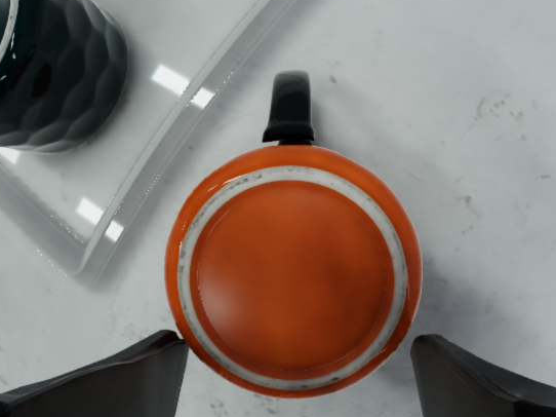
Operator: The dark green mug @ (x=10, y=64), left of the hand or right of it?
Robot: left
Operator: Determine whether the gripper is lined up with the spot at pixel (x=317, y=108) to a tolerance of 2 centimeters. Yes or no?
Robot: no
Operator: How much does the wrist need to advance for the fingertips to be even with the dark green mug @ (x=10, y=64)?
Robot: 4.3 centimeters
Operator: Distance of the spot at pixel (x=303, y=222) from the gripper fingertips?
Robot: 4.2 centimeters
